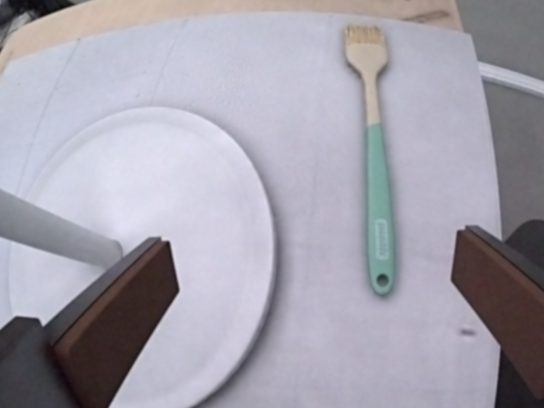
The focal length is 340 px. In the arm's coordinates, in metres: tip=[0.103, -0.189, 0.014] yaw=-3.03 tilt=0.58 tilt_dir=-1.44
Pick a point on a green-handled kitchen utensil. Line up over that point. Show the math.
Green-handled kitchen utensil: pixel (379, 223)
Where the gripper would land: (317, 292)
Error right in the image ≈ 0.036 m
Error up in the image ≈ 0.036 m
Image right, in the arm's axes = (cos(yaw), sin(yaw)) = (cos(-3.03), sin(-3.03)) = (-0.994, -0.111)
Image up, in the arm's axes = (-sin(yaw), cos(yaw)) = (0.111, -0.994)
Move = error right × image right + error up × image up = 0.036 × (-0.994, -0.111) + 0.036 × (0.111, -0.994) = (-0.032, -0.040) m
Goal = tip + move = (0.103, -0.189) + (-0.032, -0.040) = (0.071, -0.229) m
Length of the move = √((-0.032)² + (-0.040)²) = 0.051 m
Lined up before moving (within 0.02 m)? 0.051 ≥ 0.02, so no
